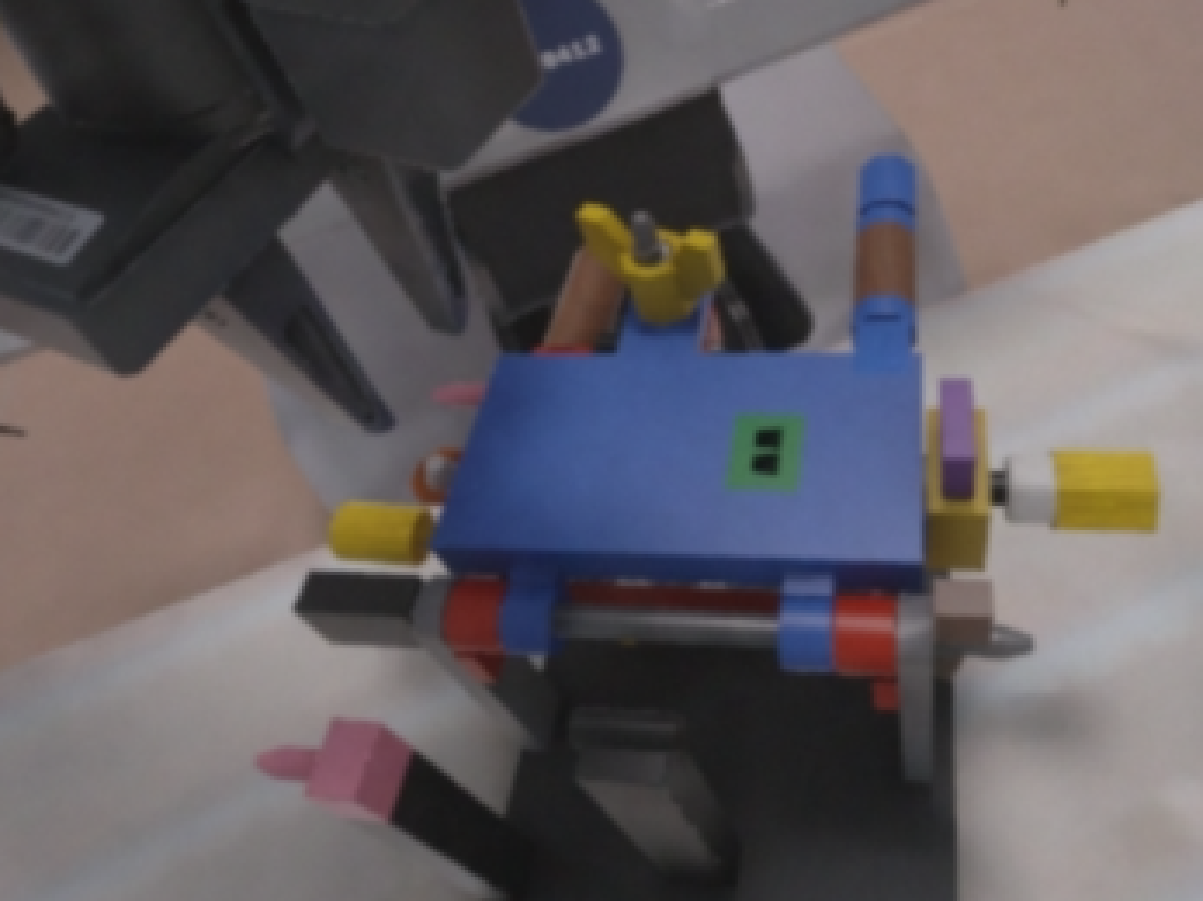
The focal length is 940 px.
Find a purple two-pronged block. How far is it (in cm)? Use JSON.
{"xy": [955, 414], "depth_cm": 22.6}
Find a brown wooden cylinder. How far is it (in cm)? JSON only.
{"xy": [896, 296], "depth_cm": 27.4}
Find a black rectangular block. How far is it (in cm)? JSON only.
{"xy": [351, 618], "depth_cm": 24.1}
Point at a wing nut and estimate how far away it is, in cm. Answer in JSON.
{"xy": [663, 285], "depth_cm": 27.0}
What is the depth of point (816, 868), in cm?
27.0
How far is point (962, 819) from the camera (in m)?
0.288
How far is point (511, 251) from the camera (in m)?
0.572
